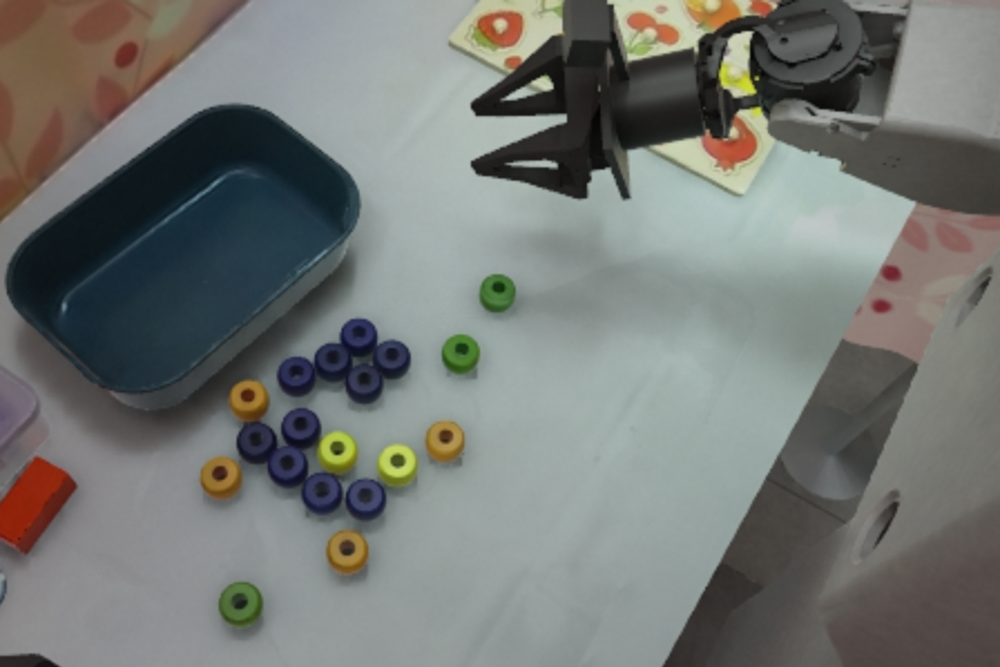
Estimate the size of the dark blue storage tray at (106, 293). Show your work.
Actual size: about 24.5 cm
Edge pixels: (62, 355), (310, 140)
Size in pixels = sqrt((310 - 62)^2 + (355 - 140)^2) = 328 px
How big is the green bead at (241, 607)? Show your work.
Actual size: about 2.8 cm
Edge pixels: (241, 582), (241, 628)
Size in pixels = 628 - 582 = 46 px
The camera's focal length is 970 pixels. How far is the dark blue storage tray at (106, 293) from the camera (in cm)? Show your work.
Depth = focal length * actual size / size in pixels = 970 * 24.5 / 328 = 72.5 cm
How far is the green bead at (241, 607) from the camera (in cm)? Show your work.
Depth = focal length * actual size / size in pixels = 970 * 2.8 / 46 = 59.0 cm
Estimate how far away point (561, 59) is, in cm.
64.1
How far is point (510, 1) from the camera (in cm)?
90.7
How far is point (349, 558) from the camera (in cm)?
64.1
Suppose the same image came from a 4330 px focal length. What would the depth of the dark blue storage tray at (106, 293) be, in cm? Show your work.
Depth = focal length * actual size / size in pixels = 4330 * 24.5 / 328 = 323.4 cm
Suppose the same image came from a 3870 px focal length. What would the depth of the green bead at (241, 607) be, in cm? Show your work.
Depth = focal length * actual size / size in pixels = 3870 * 2.8 / 46 = 235.6 cm
